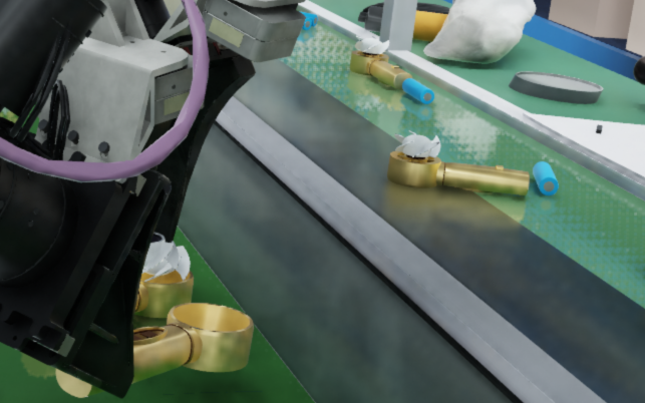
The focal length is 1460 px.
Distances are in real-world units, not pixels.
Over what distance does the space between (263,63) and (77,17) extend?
1.227 metres

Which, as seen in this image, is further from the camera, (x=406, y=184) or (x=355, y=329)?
(x=406, y=184)

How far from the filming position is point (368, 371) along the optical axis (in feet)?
2.900

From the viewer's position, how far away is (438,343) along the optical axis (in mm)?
944

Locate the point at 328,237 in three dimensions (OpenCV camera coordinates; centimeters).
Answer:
(0.5, 2.8, 114.0)

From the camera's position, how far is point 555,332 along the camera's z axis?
99.1 cm

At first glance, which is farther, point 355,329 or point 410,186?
point 410,186

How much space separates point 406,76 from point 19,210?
115.9cm

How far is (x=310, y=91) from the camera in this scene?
1.677 meters

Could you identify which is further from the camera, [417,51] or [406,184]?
[417,51]

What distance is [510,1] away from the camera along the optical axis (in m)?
2.015

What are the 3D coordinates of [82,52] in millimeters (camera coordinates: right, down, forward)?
(-110, -68, 670)

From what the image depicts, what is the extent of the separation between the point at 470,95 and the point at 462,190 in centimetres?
41.4

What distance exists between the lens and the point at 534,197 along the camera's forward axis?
1334 millimetres

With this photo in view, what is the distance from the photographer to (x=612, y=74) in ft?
6.585

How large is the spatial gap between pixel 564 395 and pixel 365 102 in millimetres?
853

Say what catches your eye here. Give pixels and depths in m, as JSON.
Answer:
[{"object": "blue battery", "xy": [424, 97], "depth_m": 1.682}, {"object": "white sheet", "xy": [616, 143], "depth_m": 1.530}, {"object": "white bag", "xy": [465, 30], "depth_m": 1.917}, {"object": "grey shallow round dish", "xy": [588, 89], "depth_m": 1.804}]

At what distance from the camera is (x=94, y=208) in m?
0.648
